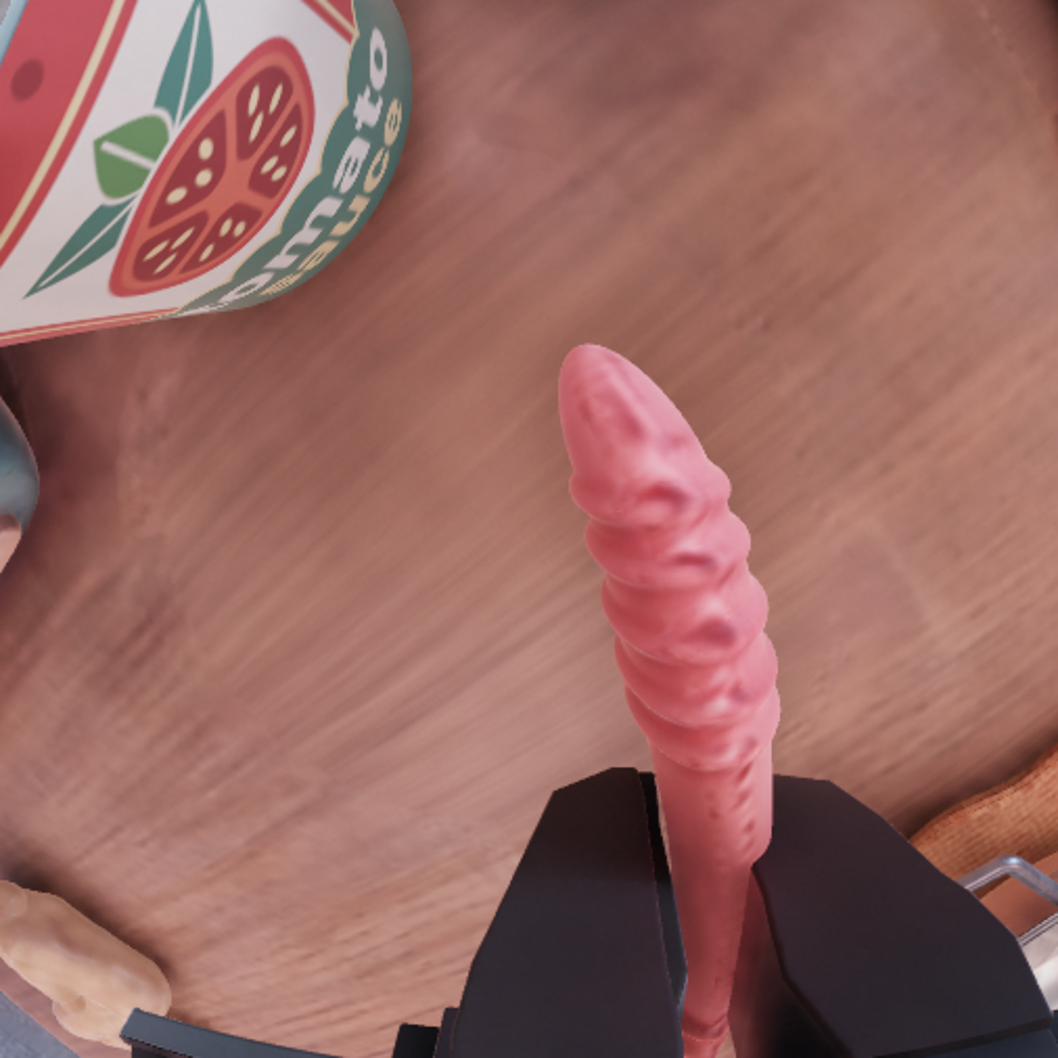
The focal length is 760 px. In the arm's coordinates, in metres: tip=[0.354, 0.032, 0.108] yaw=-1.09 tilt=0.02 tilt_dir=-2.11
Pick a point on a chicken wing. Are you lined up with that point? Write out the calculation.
Chicken wing: at (101, 1000)
Where the gripper would land: (661, 657)
Gap right in the image ≈ -0.136 m
Gap up in the image ≈ -0.101 m
Image right, in the arm's axes = (cos(yaw), sin(yaw)) = (cos(-1.09), sin(-1.09)) = (0.462, -0.887)
Image up, in the arm's axes = (-sin(yaw), cos(yaw)) = (0.887, 0.462)
Move = gap right × image right + gap up × image up = -0.136 × (0.462, -0.887) + (-0.101) × (0.887, 0.462) = (-0.152, 0.074) m
Goal = tip + move = (0.354, 0.032) + (-0.152, 0.074) = (0.202, 0.106) m
Distance to move = √((-0.152)² + 0.074²) = 0.169 m
Lined up (within 0.02 m)? 0.169 ≥ 0.02, so no
